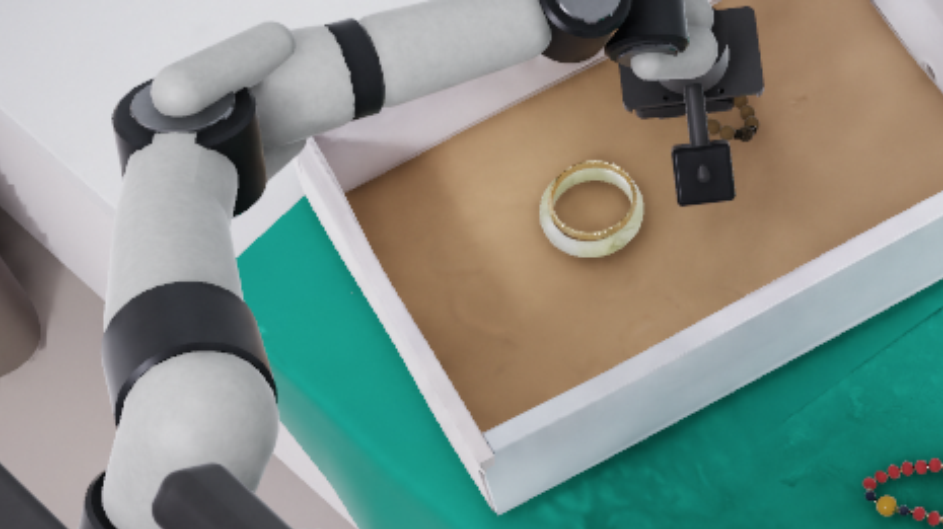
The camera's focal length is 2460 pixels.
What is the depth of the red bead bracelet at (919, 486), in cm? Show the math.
Actual size ≈ 4.5 cm
Endpoints: (916, 520), (923, 460)
Size in pixels = √((923 − 916)² + (520 − 460)²) = 60 px
Depth = focal length × actual size ÷ size in pixels = 2460 × 4.5 ÷ 60 = 184.5 cm
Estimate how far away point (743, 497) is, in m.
1.783
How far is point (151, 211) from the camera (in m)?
1.413
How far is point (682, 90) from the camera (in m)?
1.759
